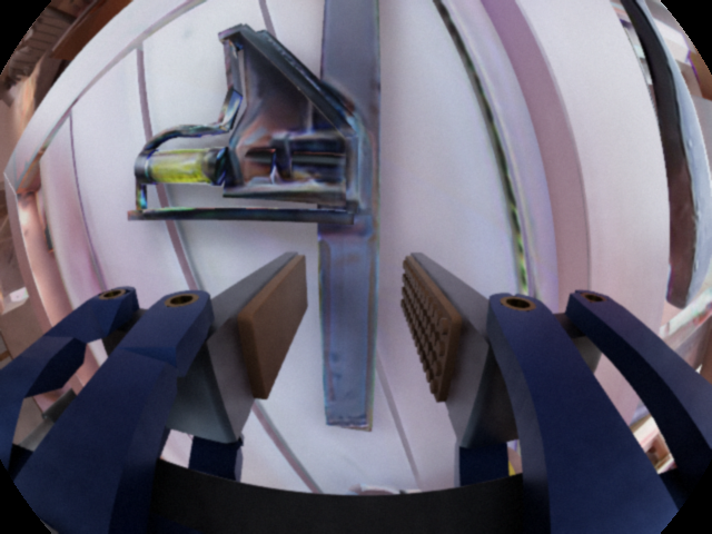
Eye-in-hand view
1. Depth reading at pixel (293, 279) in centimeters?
7.9
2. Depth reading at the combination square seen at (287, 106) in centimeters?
9.2
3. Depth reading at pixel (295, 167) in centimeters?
9.5
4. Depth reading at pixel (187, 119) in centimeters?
10.2
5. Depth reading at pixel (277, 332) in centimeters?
6.3
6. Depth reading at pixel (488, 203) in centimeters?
11.0
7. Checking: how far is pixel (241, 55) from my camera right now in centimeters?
9.5
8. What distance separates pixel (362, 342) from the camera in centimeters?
11.6
